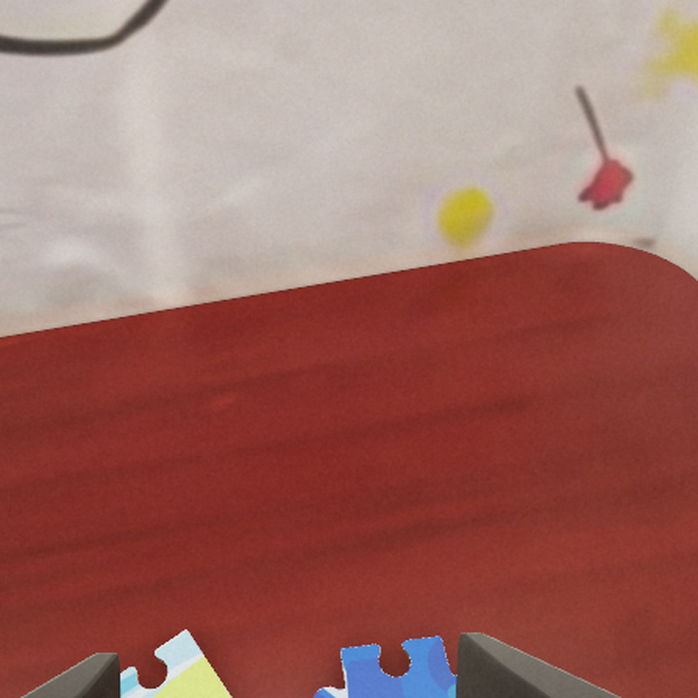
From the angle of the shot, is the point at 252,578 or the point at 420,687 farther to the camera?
the point at 252,578

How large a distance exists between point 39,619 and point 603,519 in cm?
18.2

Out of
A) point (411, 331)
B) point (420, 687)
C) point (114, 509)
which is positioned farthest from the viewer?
point (411, 331)

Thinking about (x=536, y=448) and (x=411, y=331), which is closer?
(x=536, y=448)

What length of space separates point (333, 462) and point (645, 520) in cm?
10.3

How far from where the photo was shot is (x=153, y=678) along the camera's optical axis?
231mm

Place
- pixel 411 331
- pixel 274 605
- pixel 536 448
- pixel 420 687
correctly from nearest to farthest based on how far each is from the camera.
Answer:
pixel 420 687
pixel 274 605
pixel 536 448
pixel 411 331

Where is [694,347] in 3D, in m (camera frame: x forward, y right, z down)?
(0.329, 0.134, -0.001)

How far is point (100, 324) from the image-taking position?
340 millimetres

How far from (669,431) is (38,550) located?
222mm

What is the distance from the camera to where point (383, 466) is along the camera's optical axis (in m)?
0.286

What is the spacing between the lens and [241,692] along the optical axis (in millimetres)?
229

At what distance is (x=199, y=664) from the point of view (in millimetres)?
231

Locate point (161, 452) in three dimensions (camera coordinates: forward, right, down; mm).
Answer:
(290, -69, 38)

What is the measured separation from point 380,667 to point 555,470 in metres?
0.094

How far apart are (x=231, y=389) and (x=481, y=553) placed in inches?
4.42

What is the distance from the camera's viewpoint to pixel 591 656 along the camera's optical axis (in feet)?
0.784

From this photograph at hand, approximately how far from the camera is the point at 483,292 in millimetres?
354

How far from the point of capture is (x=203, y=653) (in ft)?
0.776

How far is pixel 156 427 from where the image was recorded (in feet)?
0.979

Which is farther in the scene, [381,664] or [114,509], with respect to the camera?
[114,509]

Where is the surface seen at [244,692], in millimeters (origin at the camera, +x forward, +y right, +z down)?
(229, -30, 97)

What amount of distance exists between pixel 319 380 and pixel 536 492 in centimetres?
9.0
